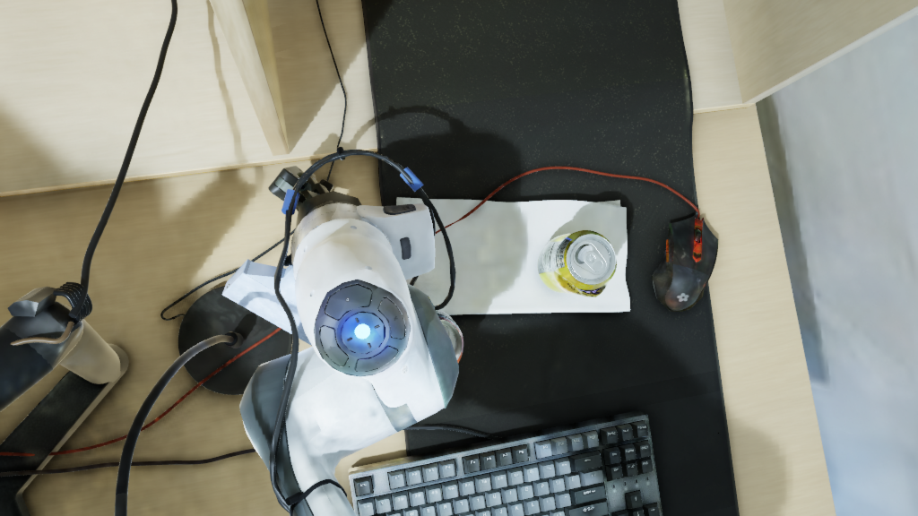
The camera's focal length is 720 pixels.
Judging by the image, how wide do you think the black computer mouse at column 682, row 295 is (cm)? Answer in JSON. Answer: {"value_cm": 6.1}
What's your best estimate of how long the black computer mouse at column 682, row 295 is (cm)? Answer in JSON. Answer: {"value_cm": 12.2}
Tell me the distance from the camera to the black computer mouse at column 682, row 295. Use cm. Answer in JSON. Answer: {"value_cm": 87.2}
